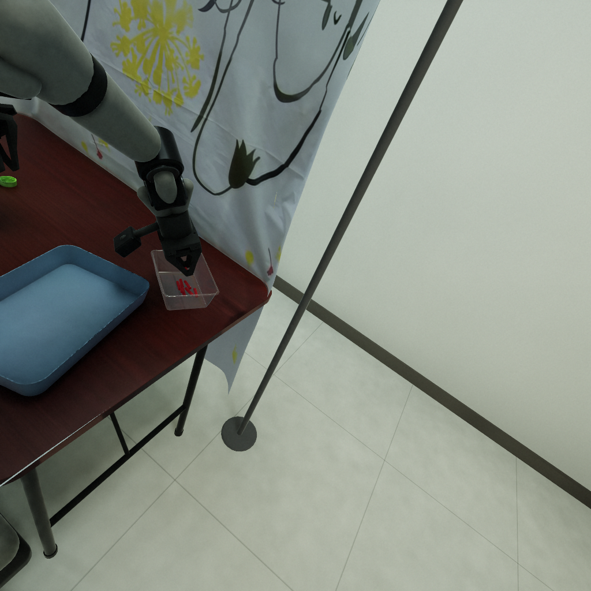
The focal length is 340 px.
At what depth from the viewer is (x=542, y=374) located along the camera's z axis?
1.517 metres

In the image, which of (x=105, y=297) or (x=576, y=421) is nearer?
(x=105, y=297)

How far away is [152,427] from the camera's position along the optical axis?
1216 mm

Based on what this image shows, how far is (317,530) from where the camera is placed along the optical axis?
115.2 centimetres

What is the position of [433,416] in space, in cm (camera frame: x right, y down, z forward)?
(70.8, 61.9, 174.0)

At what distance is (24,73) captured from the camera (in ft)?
0.899

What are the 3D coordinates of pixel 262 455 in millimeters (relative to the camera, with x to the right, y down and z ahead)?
(-123, 601, 1281)

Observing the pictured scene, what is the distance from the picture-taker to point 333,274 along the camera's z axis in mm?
1847

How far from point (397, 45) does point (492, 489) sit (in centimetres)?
190.7

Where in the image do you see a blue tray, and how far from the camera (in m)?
(67,320), 0.567 m

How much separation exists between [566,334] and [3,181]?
1941 millimetres

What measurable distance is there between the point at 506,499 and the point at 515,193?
132.4 cm

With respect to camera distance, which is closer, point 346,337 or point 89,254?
point 89,254

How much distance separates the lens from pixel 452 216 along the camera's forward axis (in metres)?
1.441

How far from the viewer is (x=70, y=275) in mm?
640

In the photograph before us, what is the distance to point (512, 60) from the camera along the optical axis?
1157mm

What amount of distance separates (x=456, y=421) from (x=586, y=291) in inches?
33.92
